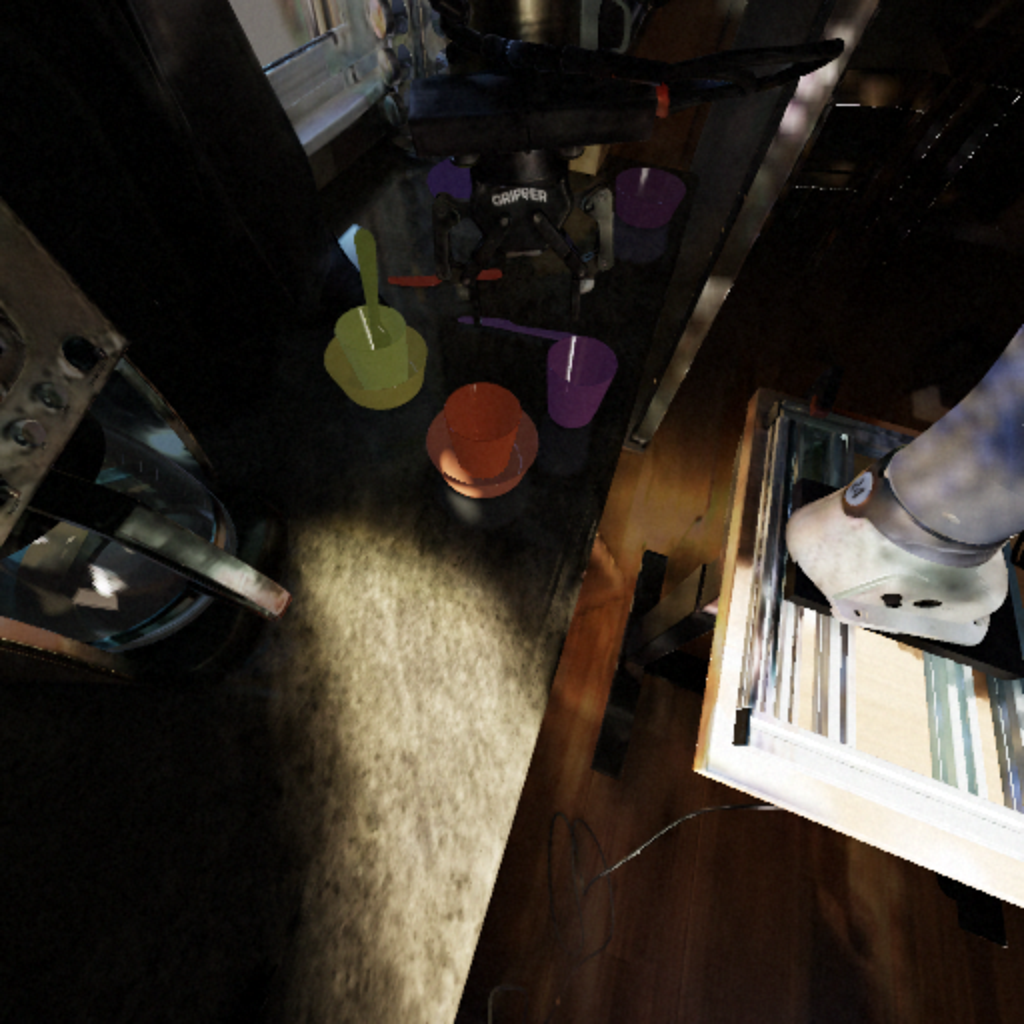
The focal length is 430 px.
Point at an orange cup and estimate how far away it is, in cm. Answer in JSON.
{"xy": [481, 445], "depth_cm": 41.4}
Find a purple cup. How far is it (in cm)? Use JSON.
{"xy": [571, 365], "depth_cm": 51.9}
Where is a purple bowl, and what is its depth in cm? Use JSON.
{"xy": [661, 191], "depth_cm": 77.4}
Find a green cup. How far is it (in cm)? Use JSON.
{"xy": [383, 363], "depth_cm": 48.1}
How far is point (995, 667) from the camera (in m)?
0.470
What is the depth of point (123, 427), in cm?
34.5
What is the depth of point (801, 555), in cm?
51.6
